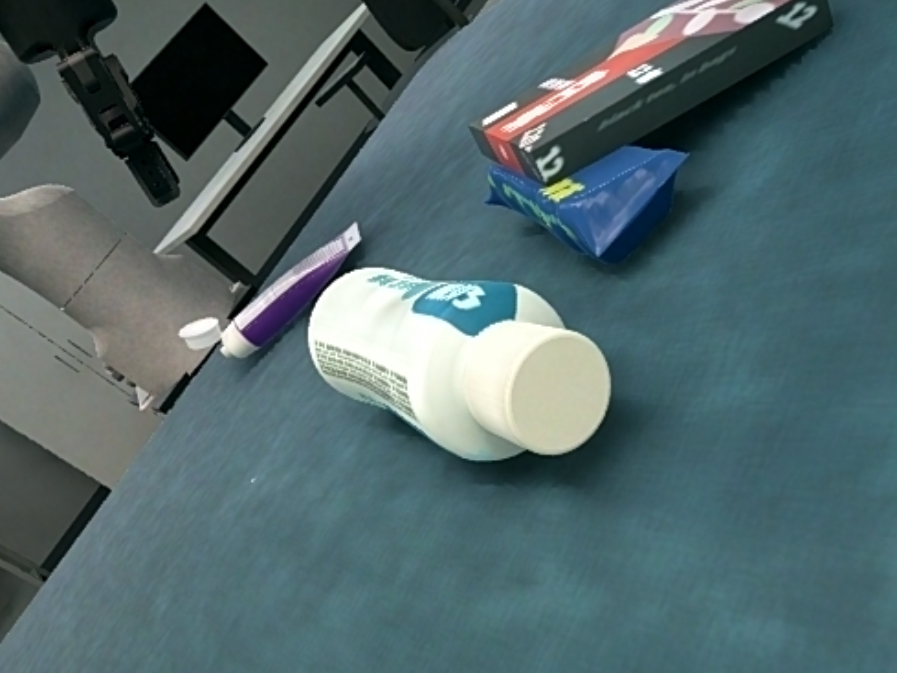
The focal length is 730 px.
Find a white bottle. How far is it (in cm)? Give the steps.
Position in the image: (408, 323)
Edge pixels: (405, 419), (451, 282)
Span in pixels = √((451 - 405)² + (419 - 282)²) = 145 px
Physical span ≈ 5.2 cm
Depth = focal length × physical span / span in pixels = 730 × 5.2 / 145 = 26.2 cm
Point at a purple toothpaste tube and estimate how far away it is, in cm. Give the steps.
Position in the image: (277, 305)
Edge pixels: (243, 337), (359, 234)
Span in pixels = √((359 - 243)² + (337 - 234)²) = 155 px
Physical span ≈ 13.0 cm
Depth = focal length × physical span / span in pixels = 730 × 13.0 / 155 = 61.2 cm
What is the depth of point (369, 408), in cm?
39.6
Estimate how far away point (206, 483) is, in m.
0.52
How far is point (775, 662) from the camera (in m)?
0.16
